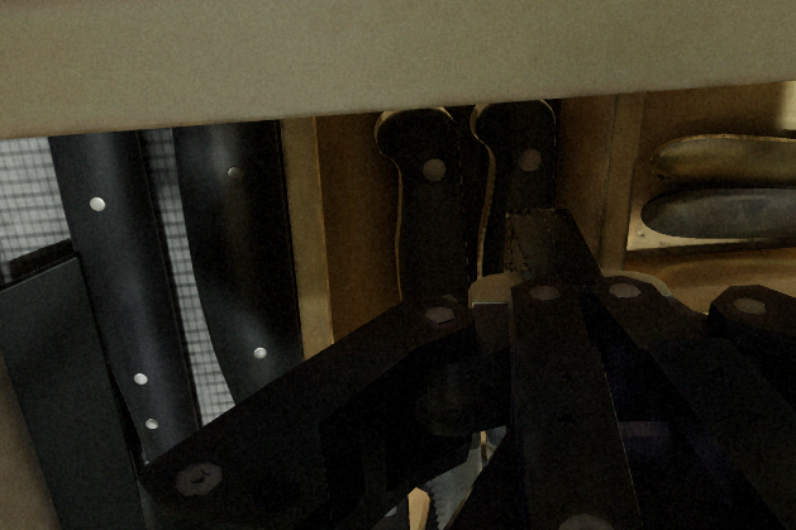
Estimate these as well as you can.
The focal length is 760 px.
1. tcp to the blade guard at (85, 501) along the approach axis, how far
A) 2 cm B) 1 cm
A
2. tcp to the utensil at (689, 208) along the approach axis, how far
3 cm
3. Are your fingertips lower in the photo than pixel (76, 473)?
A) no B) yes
A
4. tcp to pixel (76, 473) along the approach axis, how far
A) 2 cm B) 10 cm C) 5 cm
A
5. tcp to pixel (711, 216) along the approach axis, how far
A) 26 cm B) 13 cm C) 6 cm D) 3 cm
D
